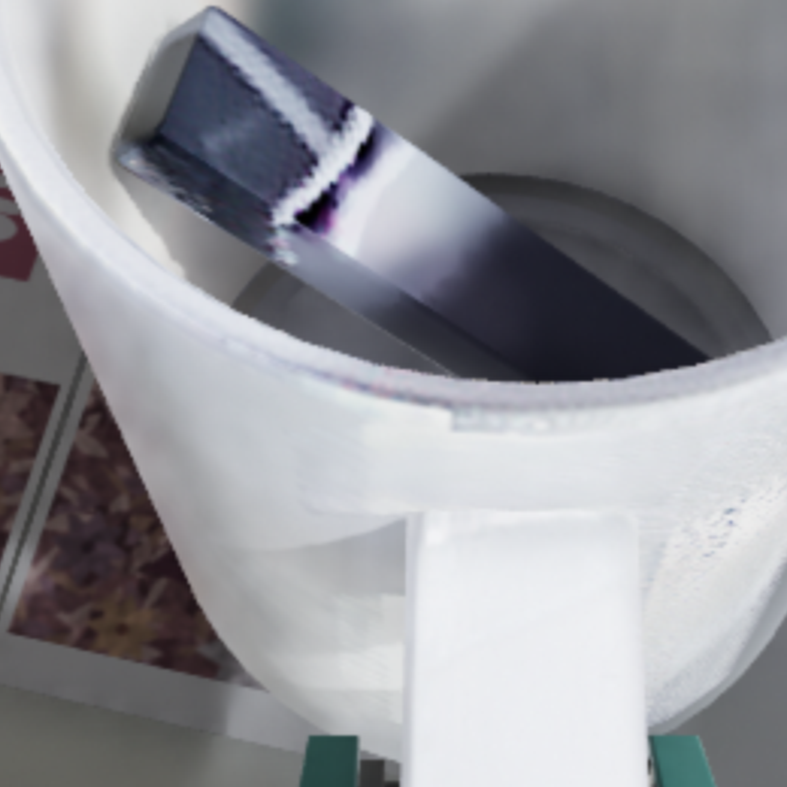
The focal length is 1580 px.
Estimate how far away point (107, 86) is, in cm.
14.8
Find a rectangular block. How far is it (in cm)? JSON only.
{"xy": [252, 122], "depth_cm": 14.9}
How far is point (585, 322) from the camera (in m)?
0.17
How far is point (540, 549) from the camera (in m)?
0.11
